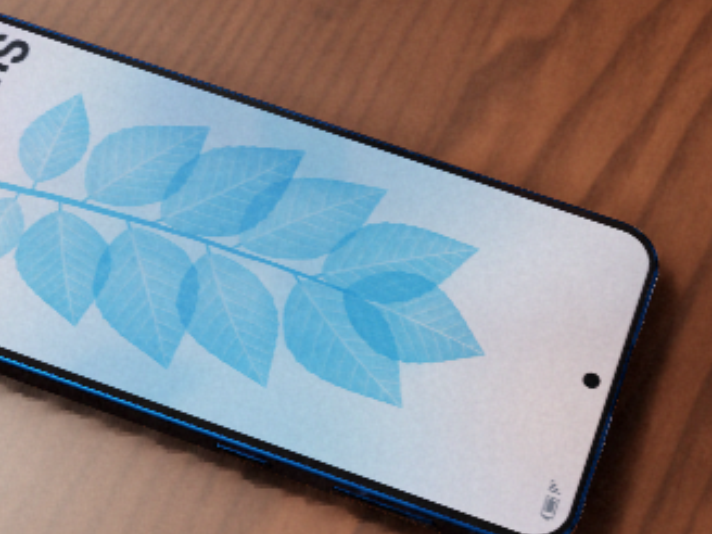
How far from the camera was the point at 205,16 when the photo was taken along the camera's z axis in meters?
0.419

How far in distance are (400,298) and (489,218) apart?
2.7 cm

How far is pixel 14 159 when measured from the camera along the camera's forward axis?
0.388m

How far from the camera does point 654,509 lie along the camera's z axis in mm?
368

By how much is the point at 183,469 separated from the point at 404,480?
4.3 centimetres

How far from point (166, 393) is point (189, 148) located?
5.6 cm

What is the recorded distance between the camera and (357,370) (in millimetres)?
369

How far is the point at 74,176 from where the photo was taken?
0.387 m

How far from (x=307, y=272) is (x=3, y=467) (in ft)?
0.230

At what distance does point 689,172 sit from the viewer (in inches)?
15.97

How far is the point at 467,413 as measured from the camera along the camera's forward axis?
365 millimetres

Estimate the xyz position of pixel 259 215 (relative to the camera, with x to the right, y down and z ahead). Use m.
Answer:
(-0.020, -0.010, 0.385)

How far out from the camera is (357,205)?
388mm

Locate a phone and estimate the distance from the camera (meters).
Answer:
[183, 281], 0.376 meters

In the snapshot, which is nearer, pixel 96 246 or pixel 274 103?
pixel 96 246

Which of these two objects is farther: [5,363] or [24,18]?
[24,18]

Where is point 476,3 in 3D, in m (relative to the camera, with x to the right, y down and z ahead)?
(0.027, -0.059, 0.424)
